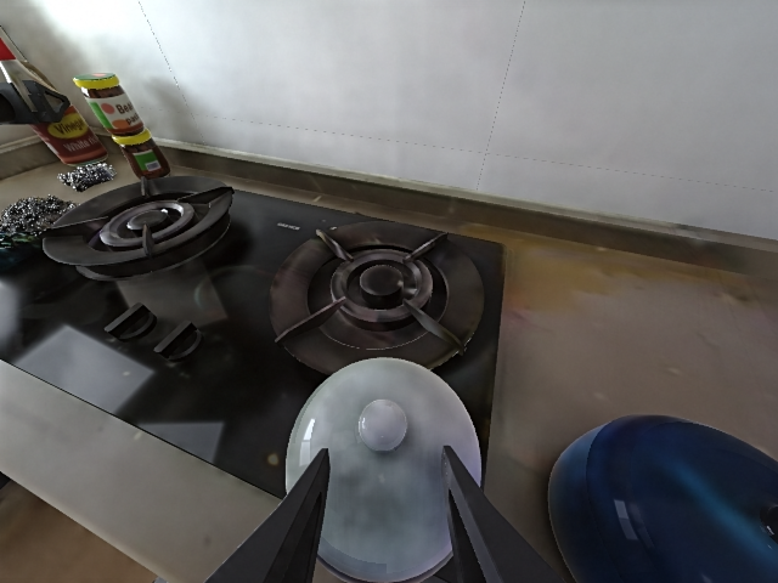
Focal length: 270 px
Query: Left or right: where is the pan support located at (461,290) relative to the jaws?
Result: right
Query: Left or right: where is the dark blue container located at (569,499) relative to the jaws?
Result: right
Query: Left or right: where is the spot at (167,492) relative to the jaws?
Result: left
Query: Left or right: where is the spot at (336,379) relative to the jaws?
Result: left
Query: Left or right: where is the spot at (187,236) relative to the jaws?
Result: left
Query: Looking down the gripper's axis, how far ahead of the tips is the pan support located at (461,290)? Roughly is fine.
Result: I'd say 22 centimetres.
